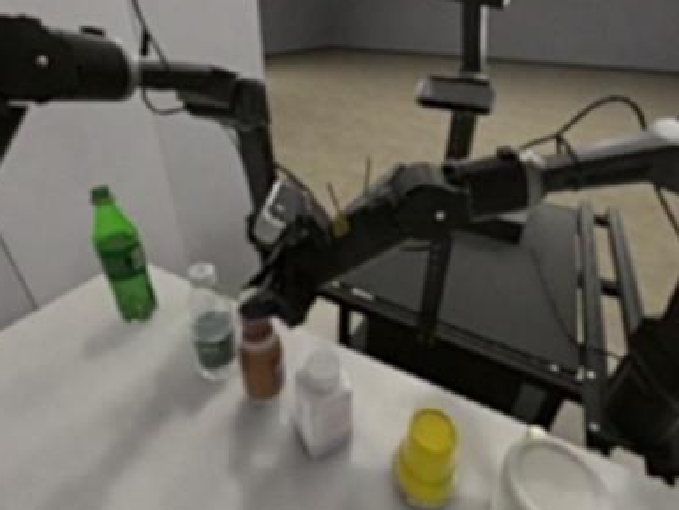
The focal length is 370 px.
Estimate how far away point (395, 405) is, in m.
0.500
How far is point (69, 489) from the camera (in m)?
0.406
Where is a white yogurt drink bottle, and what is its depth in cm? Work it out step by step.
Pixel: (325, 433)
Endpoints: (294, 412), (352, 412)
Size in pixels = 352 − 294 = 58 px
Real size ≈ 7.3 cm
Distance from the camera = focal length × real size ÷ size in pixels = 370 × 7.3 ÷ 58 = 46.6 cm
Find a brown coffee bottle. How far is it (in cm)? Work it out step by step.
Pixel: (258, 378)
Endpoints: (238, 358), (283, 358)
Size in pixels = 283 − 238 = 45 px
Real size ≈ 5.5 cm
Distance from the camera = focal length × real size ÷ size in pixels = 370 × 5.5 ÷ 45 = 45.2 cm
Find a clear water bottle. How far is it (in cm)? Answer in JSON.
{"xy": [214, 325], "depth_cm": 47.6}
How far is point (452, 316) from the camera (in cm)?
73.4
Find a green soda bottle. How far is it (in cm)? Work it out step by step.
Pixel: (131, 265)
Endpoints: (98, 187), (143, 322)
Size in pixels = √((143 − 98)² + (322 − 187)²) = 142 px
Real size ≈ 23.4 cm
Distance from the camera = focal length × real size ÷ size in pixels = 370 × 23.4 ÷ 142 = 61.0 cm
